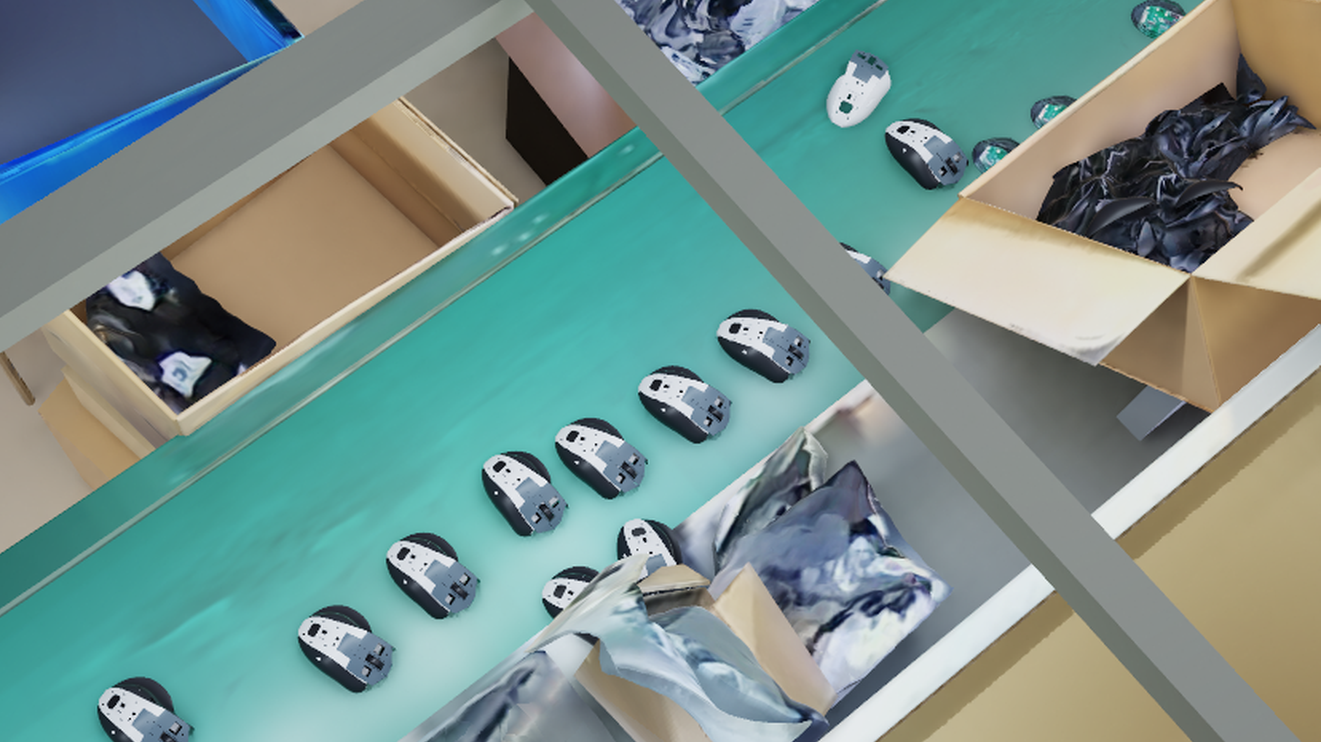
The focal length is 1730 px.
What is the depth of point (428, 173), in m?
2.380
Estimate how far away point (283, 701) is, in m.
1.990
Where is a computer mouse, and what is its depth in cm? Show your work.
Pixel: (594, 452)
Endpoints: (568, 424), (633, 489)
Size in pixels = sqrt((633 - 568)^2 + (489 - 424)^2) = 92 px
True size ≈ 11.4 cm
Distance = focal length * true size / size in pixels = 1730 * 11.4 / 92 = 214.4 cm
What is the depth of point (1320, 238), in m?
1.782
